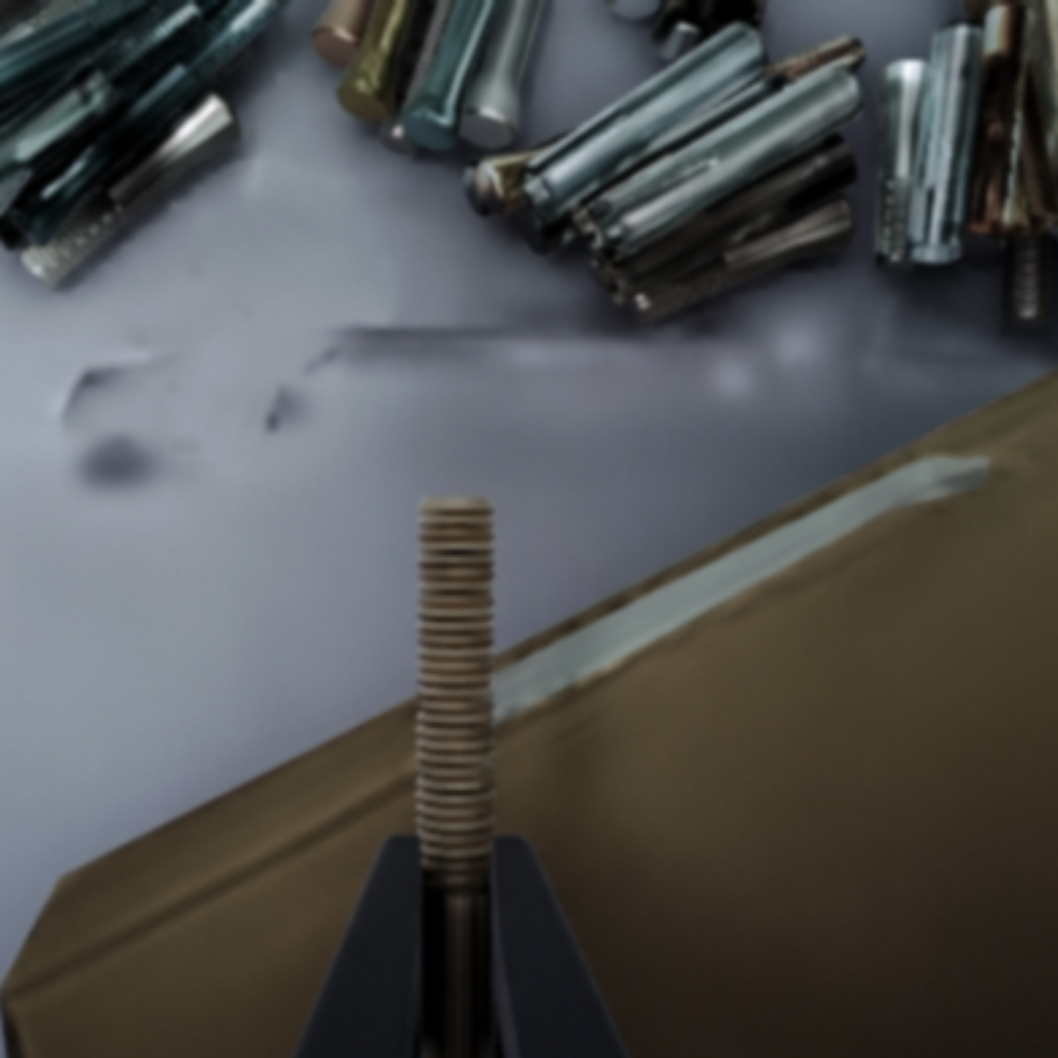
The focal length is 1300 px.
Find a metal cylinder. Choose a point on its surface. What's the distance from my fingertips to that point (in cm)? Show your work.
Where the fingertips would meet: pixel (456, 875), depth ≈ 12.5 cm
Metal cylinder: pixel (683, 87), depth ≈ 21.9 cm
Forward = object depth - fingertip depth = 21.9 - 12.5 = 9.4 cm
Right of the fingertips ≈ 3.9 cm
Down from the fingertips ≈ -10.8 cm
Distance = √(forward² + right² + down²) = √(9.4² + 3.9² + (-10.8)²) = 14.8 cm
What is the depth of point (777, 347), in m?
0.234
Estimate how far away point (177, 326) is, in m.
0.234
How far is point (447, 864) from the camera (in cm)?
12.2
